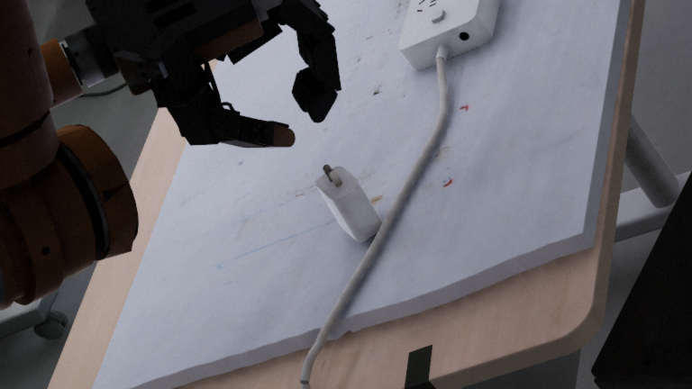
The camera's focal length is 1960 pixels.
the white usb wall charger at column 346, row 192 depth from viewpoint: 160 cm
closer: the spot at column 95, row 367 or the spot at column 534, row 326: The spot at column 534, row 326
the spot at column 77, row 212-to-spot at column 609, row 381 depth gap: 43 cm
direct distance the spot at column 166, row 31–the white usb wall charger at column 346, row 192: 20 cm
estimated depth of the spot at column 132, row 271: 188 cm
